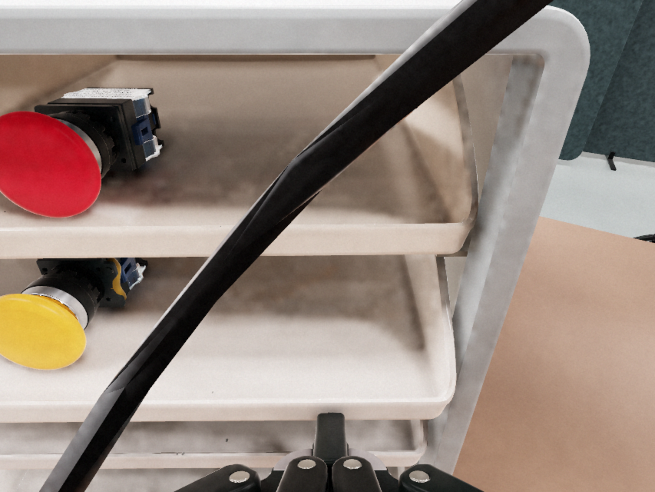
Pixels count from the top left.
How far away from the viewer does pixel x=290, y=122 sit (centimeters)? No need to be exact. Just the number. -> 25
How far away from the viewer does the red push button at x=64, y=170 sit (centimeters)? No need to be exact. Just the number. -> 15
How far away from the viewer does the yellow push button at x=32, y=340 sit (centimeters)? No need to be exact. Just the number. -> 17
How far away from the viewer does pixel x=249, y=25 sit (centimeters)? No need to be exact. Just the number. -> 10
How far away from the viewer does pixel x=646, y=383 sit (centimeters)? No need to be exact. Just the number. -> 36
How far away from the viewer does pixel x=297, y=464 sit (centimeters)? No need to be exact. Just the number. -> 12
